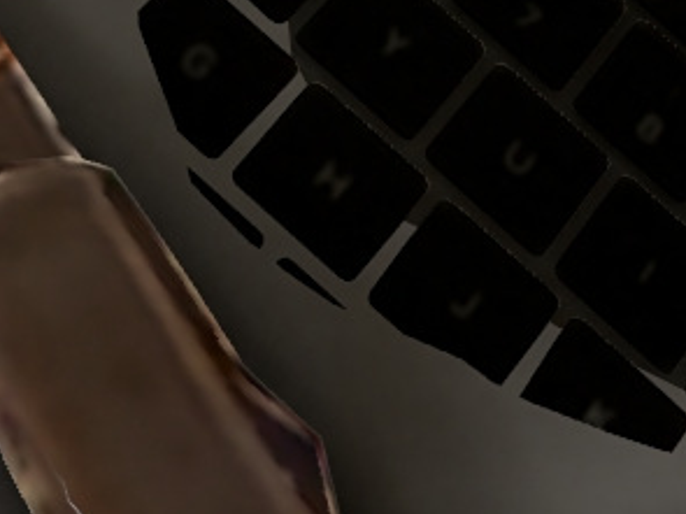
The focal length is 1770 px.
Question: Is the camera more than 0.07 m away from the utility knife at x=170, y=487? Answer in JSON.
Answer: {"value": true}

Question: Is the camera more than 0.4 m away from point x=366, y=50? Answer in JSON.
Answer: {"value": false}

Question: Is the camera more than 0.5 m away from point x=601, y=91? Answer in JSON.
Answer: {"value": false}

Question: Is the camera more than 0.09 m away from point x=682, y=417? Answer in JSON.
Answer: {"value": true}

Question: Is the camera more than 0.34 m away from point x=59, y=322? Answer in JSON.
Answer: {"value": false}

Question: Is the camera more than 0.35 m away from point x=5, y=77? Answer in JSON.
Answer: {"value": false}

